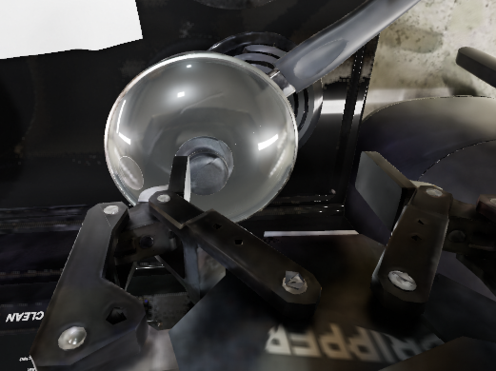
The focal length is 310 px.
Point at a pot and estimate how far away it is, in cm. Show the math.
Position in the image: (297, 77)
Edge pixels: (346, 14), (366, 42)
Size in the image = √((366 − 346)² + (42 − 14)²) = 34 px
Actual size ≈ 3.0 cm
Distance from the camera = focal length × actual size ÷ size in the image = 310 × 3.0 ÷ 34 = 27.4 cm
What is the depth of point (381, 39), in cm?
42.1
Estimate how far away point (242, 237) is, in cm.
8.7
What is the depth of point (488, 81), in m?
0.356
